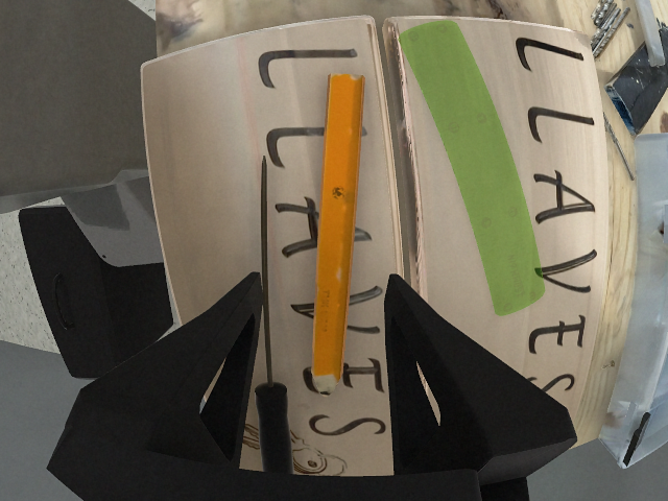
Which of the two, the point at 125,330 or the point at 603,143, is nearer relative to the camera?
the point at 603,143

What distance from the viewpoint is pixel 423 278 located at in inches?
6.64

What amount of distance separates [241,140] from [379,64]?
7.6cm

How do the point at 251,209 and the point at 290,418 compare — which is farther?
the point at 290,418

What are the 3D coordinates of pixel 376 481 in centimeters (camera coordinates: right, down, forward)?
(0.6, 3.2, 3.9)

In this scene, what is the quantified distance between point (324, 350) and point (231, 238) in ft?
0.24

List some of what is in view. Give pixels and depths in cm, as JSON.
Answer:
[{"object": "orange carpenter pencil", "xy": [328, 377], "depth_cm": 17.0}, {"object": "translucent white strip", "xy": [655, 57], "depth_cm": 13.2}, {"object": "green plastic ruler", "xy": [500, 234], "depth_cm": 15.9}, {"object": "wooden sign", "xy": [528, 80], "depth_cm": 14.1}]

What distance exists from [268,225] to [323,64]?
82 millimetres

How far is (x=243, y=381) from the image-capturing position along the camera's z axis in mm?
97

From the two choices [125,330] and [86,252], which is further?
[125,330]

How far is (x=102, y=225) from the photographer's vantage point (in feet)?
1.87

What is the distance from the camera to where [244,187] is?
15.7 centimetres

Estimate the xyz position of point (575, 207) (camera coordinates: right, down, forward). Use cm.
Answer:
(13.5, -2.4, 15.4)

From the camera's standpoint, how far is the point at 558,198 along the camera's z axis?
15.4cm

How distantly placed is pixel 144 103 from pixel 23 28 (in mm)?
100

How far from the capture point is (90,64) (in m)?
0.17

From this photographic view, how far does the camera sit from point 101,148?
196 mm

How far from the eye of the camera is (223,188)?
0.16 meters
